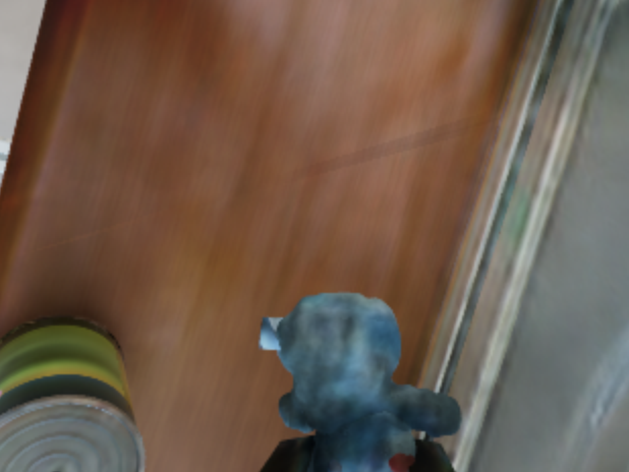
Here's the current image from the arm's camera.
The camera sees the can near (x=21, y=440) at a depth of 155 millimetres.
The point at (x=568, y=271) and the blue stuffed toy near (x=328, y=363) differ in depth, and the closer of them is the blue stuffed toy near (x=328, y=363).
Of the point at (x=231, y=165) and the point at (x=420, y=214), the one farther from the camera is the point at (x=420, y=214).
The distance from the camera to the point at (x=241, y=357) is 236 millimetres.
